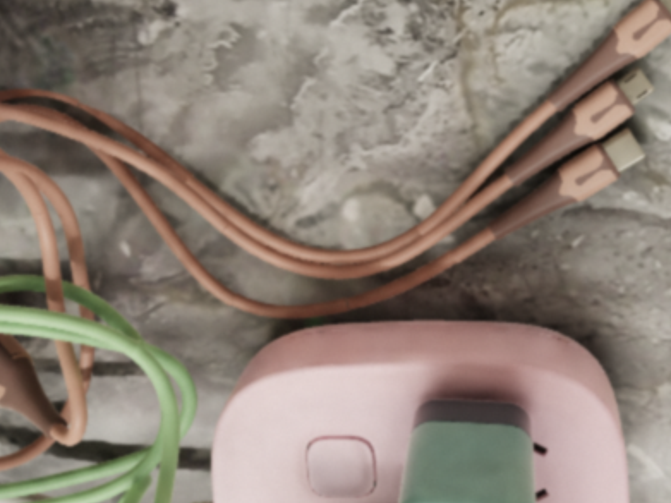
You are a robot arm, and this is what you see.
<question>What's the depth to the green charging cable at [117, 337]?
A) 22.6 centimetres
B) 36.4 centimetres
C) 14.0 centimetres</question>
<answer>A) 22.6 centimetres</answer>
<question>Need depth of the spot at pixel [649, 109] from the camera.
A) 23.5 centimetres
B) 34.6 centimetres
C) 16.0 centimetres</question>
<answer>A) 23.5 centimetres</answer>
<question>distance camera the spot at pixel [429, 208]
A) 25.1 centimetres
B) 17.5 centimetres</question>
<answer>A) 25.1 centimetres</answer>
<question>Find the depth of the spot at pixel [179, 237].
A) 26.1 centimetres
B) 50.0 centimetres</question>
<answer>A) 26.1 centimetres</answer>
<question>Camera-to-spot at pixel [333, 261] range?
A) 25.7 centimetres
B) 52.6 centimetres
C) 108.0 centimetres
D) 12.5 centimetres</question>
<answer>A) 25.7 centimetres</answer>
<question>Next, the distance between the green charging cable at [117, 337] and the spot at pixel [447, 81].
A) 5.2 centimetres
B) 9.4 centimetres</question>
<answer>B) 9.4 centimetres</answer>
